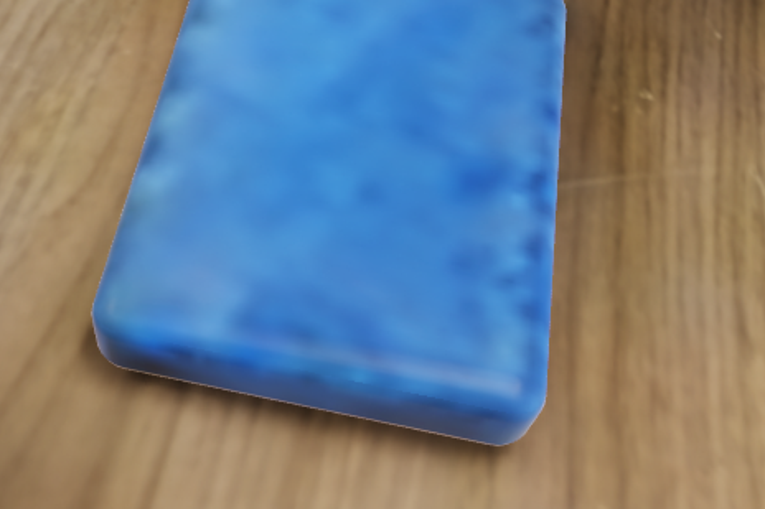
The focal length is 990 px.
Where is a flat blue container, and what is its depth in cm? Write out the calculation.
Pixel: (281, 239)
Opposite edges: (153, 115), (555, 199)
Size in pixels = √((555 - 153)² + (199 - 115)²) = 411 px
Real size ≈ 8.6 cm
Distance from the camera = focal length × real size / size in pixels = 990 × 8.6 / 411 = 20.7 cm
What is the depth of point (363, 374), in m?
0.182
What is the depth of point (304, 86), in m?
0.216
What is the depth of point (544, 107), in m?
0.219
